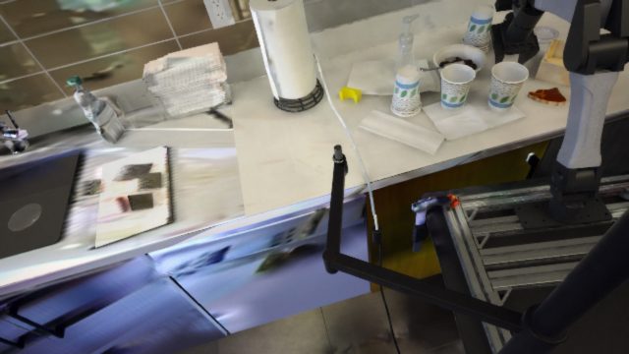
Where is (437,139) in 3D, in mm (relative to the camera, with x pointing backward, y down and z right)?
(-992, -103, 337)

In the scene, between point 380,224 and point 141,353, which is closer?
point 380,224

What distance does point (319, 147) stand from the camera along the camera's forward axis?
1045 mm

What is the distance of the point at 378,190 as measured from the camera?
0.994 meters

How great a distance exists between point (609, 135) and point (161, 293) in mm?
1425

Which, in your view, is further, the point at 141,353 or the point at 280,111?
the point at 141,353

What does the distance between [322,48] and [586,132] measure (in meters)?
0.851

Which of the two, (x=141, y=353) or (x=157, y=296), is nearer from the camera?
(x=157, y=296)

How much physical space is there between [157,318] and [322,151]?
80.8 cm

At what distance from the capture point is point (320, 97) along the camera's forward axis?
117.2cm

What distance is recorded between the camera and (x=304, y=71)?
1.066 metres

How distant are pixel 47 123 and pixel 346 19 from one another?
1093mm

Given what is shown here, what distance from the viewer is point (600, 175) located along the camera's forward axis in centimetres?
76.1

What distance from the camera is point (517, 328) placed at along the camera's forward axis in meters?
0.471

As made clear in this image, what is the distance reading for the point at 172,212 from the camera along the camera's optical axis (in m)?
0.964

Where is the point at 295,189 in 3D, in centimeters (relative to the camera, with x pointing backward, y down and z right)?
(-95.9, 3.2, -5.1)

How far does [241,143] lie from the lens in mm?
1104
